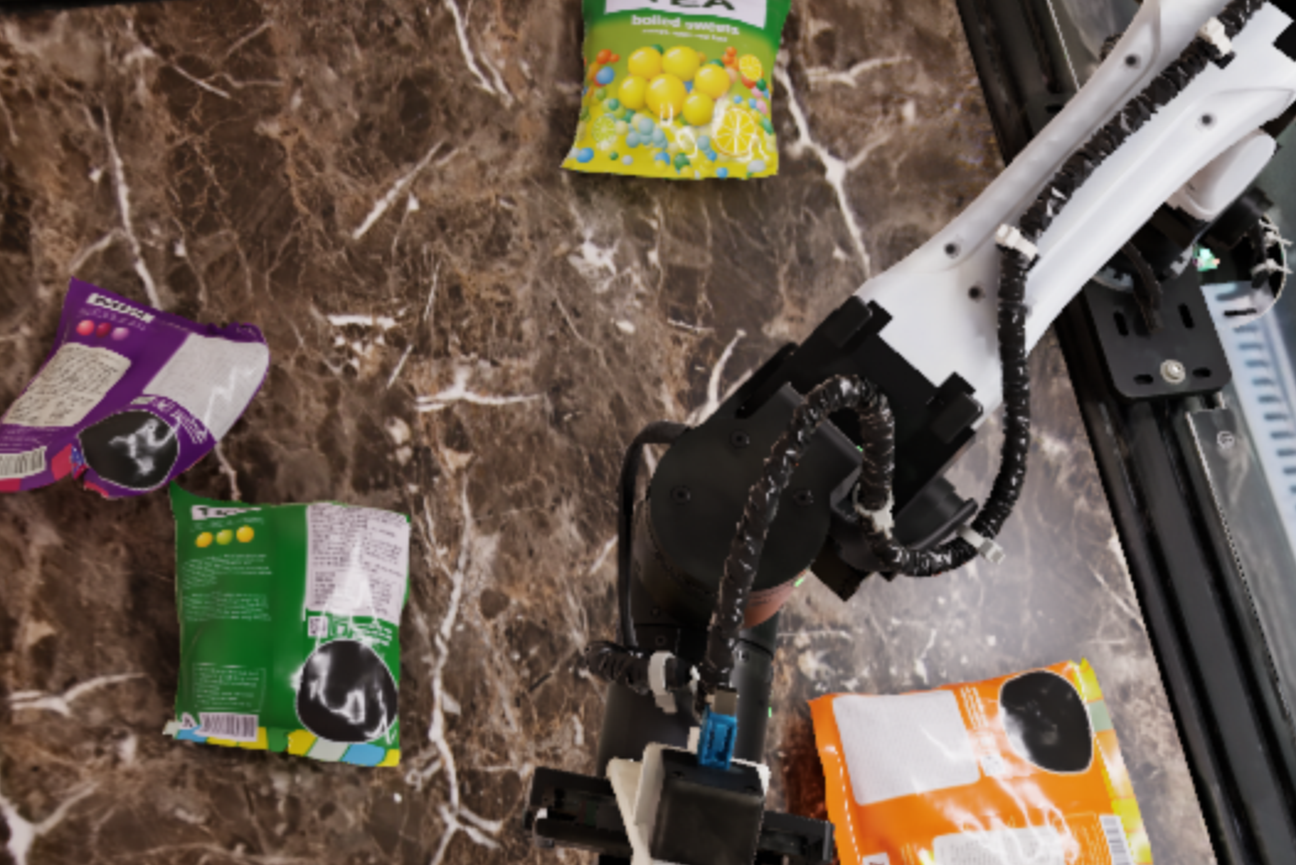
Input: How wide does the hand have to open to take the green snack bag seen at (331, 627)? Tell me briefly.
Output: Probably around 4.5 inches.
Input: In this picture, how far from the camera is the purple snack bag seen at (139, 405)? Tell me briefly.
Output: The camera is 38.1 inches from the purple snack bag seen at (139, 405).
